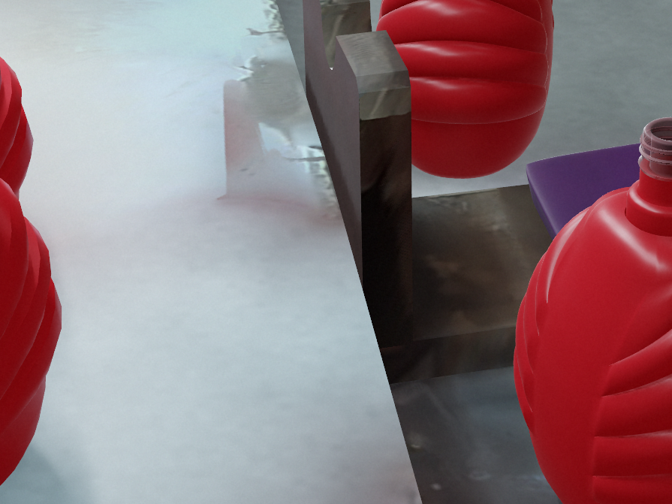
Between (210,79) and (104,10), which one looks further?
(104,10)

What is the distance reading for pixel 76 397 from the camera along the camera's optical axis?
71.4 centimetres

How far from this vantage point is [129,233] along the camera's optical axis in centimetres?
80.8

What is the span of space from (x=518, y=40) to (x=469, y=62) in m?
0.03

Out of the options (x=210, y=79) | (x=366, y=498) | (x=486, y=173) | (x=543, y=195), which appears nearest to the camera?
(x=366, y=498)

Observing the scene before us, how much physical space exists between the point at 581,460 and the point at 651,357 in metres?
0.06

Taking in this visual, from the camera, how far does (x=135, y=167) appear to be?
85.3 cm

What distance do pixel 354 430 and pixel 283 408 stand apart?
0.03m

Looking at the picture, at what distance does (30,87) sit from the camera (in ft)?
3.01

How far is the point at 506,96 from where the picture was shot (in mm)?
1033

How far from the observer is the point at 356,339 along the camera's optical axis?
2.432 ft

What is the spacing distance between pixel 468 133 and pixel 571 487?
278 millimetres

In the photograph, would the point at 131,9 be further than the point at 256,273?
Yes

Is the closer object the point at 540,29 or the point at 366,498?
the point at 366,498

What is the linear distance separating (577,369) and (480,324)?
14.0 cm

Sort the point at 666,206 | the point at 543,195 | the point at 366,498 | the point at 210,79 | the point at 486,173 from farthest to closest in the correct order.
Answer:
the point at 486,173, the point at 543,195, the point at 210,79, the point at 666,206, the point at 366,498

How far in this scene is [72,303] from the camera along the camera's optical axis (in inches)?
30.15

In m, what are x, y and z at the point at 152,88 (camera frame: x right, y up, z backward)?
(-0.077, 0.069, -0.914)

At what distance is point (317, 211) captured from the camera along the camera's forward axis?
81.9 cm

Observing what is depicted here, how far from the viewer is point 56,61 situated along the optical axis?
3.081 ft

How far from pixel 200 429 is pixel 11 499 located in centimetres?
6.6

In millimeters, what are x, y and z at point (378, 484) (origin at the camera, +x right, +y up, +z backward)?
(13, -71, -669)

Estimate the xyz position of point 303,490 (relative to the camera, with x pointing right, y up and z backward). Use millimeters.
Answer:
(-10, -73, -667)
